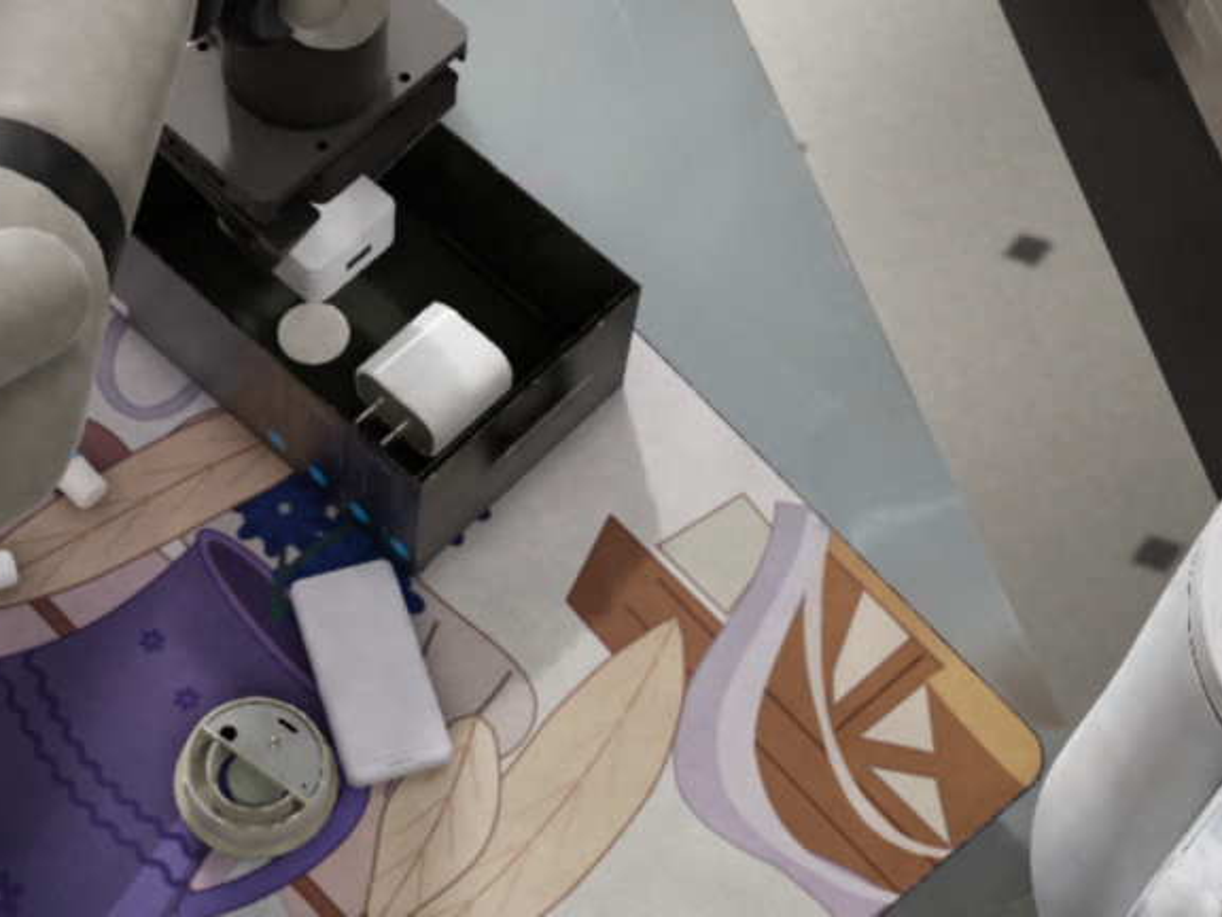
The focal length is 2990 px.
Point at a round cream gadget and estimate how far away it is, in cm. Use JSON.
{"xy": [270, 737], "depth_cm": 104.3}
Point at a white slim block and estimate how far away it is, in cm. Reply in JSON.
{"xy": [406, 729], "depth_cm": 106.2}
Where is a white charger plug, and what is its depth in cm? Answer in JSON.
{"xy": [410, 385], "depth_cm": 110.1}
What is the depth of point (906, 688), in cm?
109.1
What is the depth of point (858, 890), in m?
1.053
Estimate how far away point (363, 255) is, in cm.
110.0
